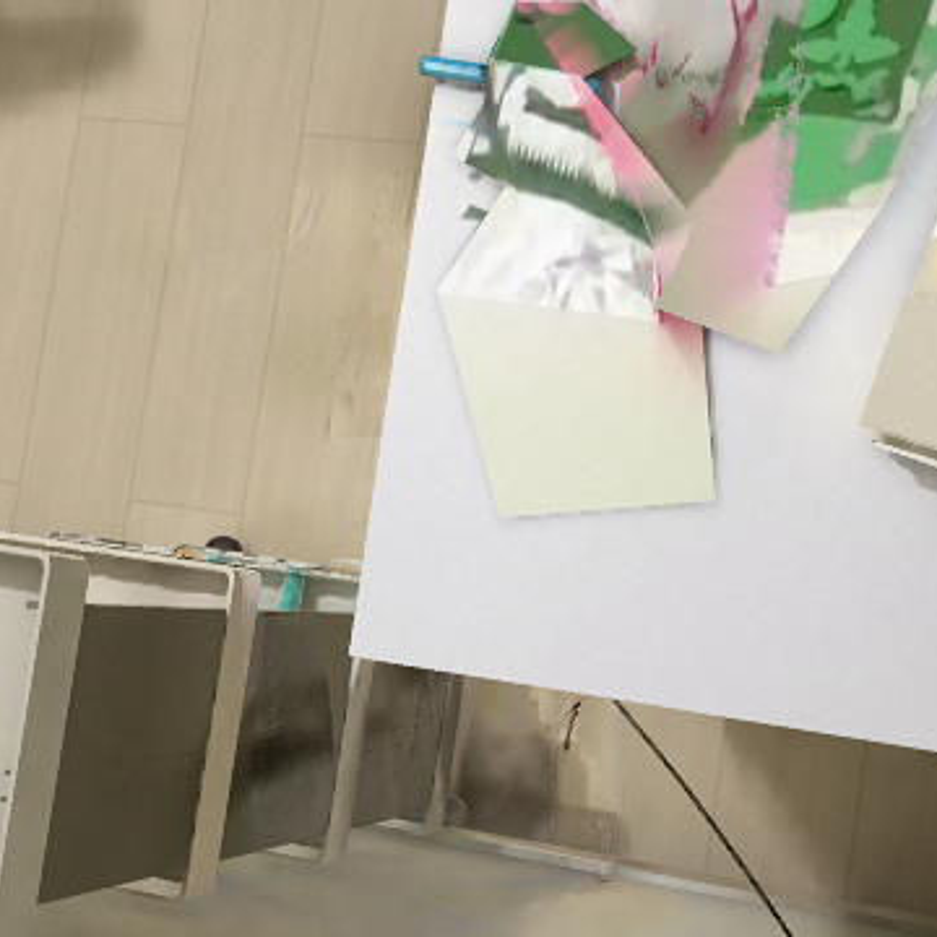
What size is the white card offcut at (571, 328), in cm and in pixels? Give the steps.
Physical span ≈ 30.0 cm
Opposite edges: (550, 70), (586, 510)
Span in the image = √((586 − 550)² + (510 − 70)²) = 441 px
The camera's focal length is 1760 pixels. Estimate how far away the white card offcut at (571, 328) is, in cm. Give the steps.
Distance from the camera = focal length × physical span / span in the image = 1760 × 30.0 / 441 = 119.7 cm
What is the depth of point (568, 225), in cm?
119.1
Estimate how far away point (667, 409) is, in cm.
116.5
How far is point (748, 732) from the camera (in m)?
1.884
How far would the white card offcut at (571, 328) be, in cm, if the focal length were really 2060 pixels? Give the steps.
Distance from the camera = focal length × physical span / span in the image = 2060 × 30.0 / 441 = 140.1 cm
